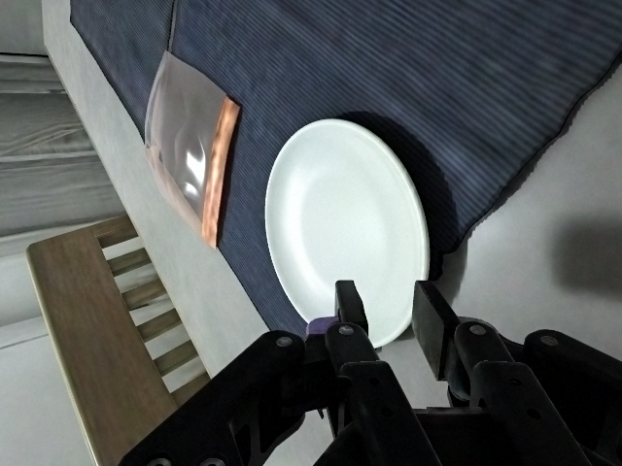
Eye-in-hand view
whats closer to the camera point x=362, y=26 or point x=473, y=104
point x=473, y=104

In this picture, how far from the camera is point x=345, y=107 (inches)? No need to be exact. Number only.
10

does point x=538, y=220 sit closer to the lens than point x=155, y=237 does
yes

